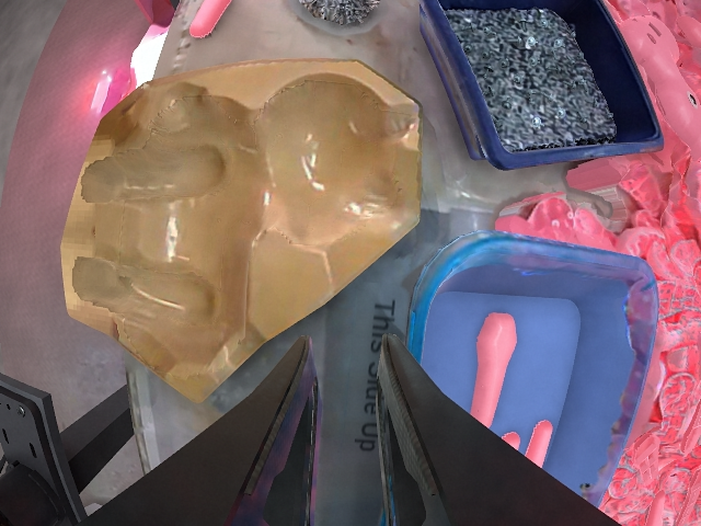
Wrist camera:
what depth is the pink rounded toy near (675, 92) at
Its depth is about 14.3 centimetres.
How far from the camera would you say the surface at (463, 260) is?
It's roughly 12.9 centimetres from the lens.
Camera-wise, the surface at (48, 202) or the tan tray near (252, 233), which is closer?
The tan tray near (252, 233) is closer.
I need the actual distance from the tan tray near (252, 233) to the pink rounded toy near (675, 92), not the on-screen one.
Around 33.4 centimetres, point to point.
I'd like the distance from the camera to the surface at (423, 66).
About 18.9 centimetres.
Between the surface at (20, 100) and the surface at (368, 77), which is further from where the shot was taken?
It's the surface at (20, 100).
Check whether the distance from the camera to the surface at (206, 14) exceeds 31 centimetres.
no
